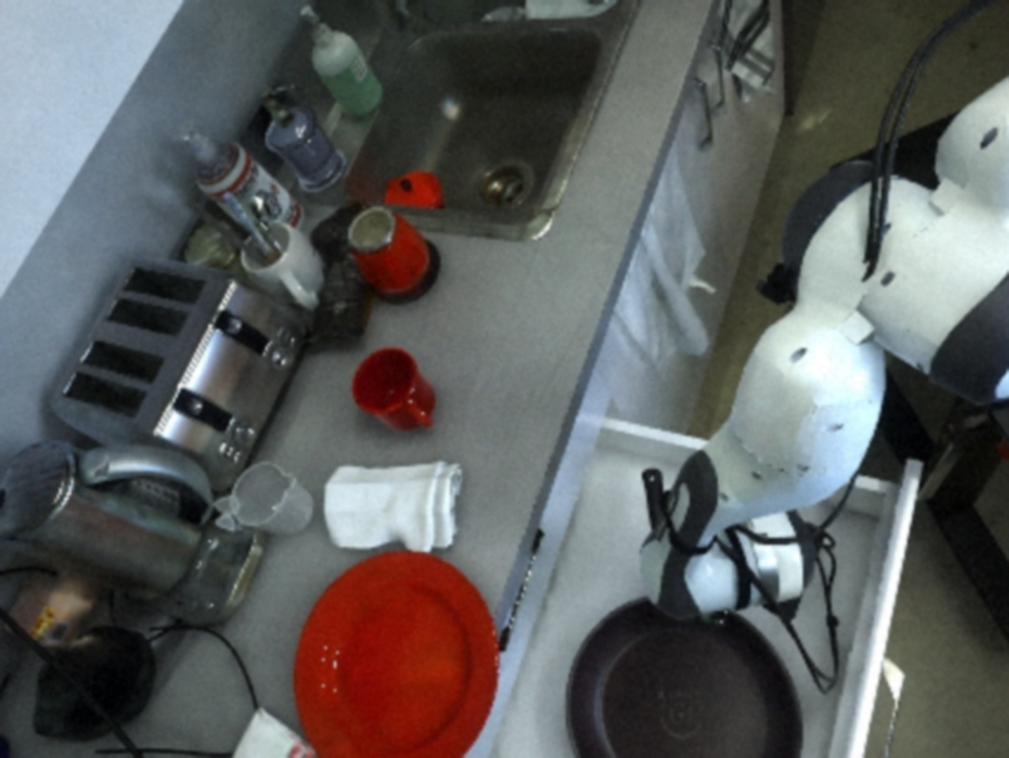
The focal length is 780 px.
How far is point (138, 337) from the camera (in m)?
1.05
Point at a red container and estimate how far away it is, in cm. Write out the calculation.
Position in the image: (403, 278)
Edge pixels: (369, 284), (424, 239)
Span in the image = √((424 - 369)² + (284 - 239)²) = 71 px
True span ≈ 10.1 cm
Depth = focal length × true span / span in the image = 780 × 10.1 / 71 = 111.0 cm
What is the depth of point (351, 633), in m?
0.94
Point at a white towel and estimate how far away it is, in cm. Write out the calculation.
Position in the image: (349, 491)
Edge pixels: (393, 467), (393, 539)
Span in the image = 539 - 467 = 72 px
True span ≈ 9.1 cm
Depth = focal length × true span / span in the image = 780 × 9.1 / 72 = 98.6 cm
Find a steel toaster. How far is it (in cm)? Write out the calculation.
Position in the image: (219, 361)
Edge pixels: (96, 322), (276, 412)
Span in the image = √((276 - 96)² + (412 - 322)²) = 201 px
True span ≈ 27.9 cm
Depth = focal length × true span / span in the image = 780 × 27.9 / 201 = 108.3 cm
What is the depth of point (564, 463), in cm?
108.0
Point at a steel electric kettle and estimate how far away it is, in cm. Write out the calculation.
Position in the image: (43, 493)
Edge pixels: (6, 464), (198, 543)
Span in the image = √((198 - 6)² + (543 - 464)²) = 208 px
True span ≈ 25.5 cm
Depth = focal length × true span / span in the image = 780 × 25.5 / 208 = 95.6 cm
